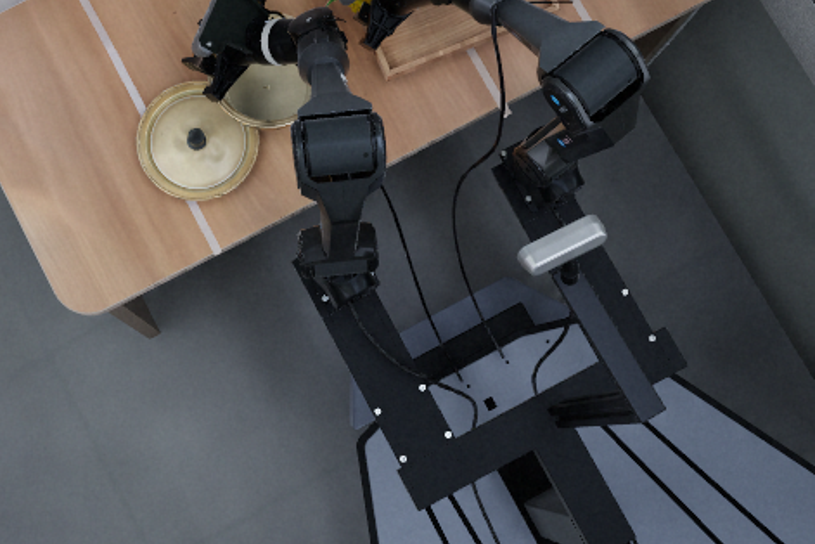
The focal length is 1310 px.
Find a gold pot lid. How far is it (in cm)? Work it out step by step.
Pixel: (180, 125)
Opposite edges: (150, 104), (236, 187)
Span in the image = √((236 - 150)² + (187 - 104)²) = 120 px
True span ≈ 16.8 cm
Distance = focal length × true span / span in the image = 1310 × 16.8 / 120 = 183.4 cm
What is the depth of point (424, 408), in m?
1.748
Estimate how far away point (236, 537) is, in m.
2.431
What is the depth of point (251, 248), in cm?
253.0
